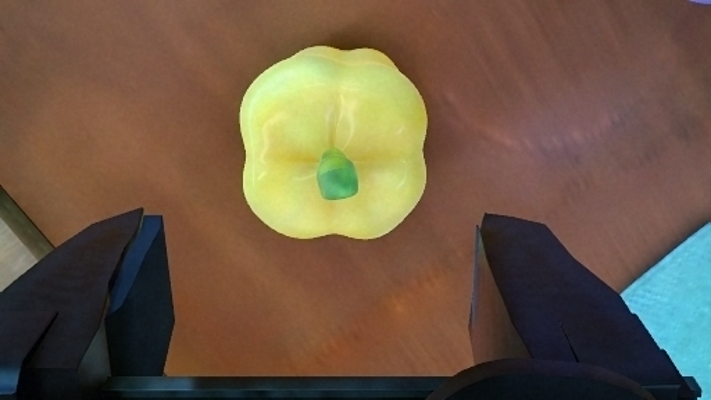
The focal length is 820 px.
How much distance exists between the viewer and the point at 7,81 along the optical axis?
0.240 m

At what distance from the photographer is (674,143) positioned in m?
0.247

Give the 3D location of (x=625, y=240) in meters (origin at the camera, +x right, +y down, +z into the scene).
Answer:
(0.085, 0.013, 0.259)

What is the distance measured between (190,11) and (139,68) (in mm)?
23

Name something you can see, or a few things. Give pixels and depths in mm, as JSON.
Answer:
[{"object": "yellow bell pepper", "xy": [306, 177], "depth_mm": 195}]

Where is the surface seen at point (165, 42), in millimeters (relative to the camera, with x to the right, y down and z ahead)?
(-54, -45, 235)

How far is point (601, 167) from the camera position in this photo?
0.250m

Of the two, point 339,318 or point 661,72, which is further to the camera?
point 339,318

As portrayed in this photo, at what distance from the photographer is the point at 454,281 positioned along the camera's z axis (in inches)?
10.39

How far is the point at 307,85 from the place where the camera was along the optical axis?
189mm

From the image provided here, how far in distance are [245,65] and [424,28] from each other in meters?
0.053

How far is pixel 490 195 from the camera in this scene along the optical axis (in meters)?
0.253

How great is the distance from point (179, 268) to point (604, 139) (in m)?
0.137

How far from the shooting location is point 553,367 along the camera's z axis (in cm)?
8.6

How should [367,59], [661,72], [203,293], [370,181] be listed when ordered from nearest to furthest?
[370,181], [367,59], [661,72], [203,293]

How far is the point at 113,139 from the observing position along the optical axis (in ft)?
0.807

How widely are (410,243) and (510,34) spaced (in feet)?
0.233
